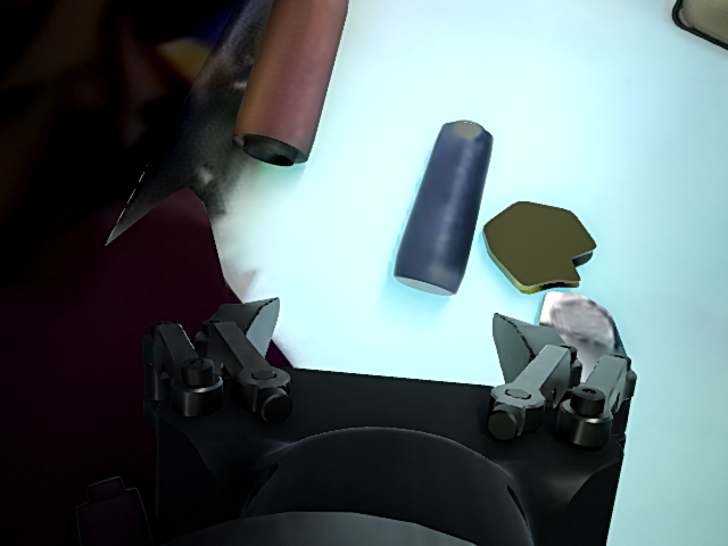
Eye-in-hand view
what is distance of the brown cylinder near 290,129 to the camera Answer: 15.0 inches
Please determine how far apart the slate-blue tapered cylinder near 452,220 and the brown cylinder near 290,129 are. Answer: 4.3 inches
Depth of pixel 703,30 minus depth of the slate-blue tapered cylinder near 452,220? Answer: 2.4 inches
Would you say pixel 457,536 is behind pixel 267,60, depth-wise, from the camera's view? Answer: no
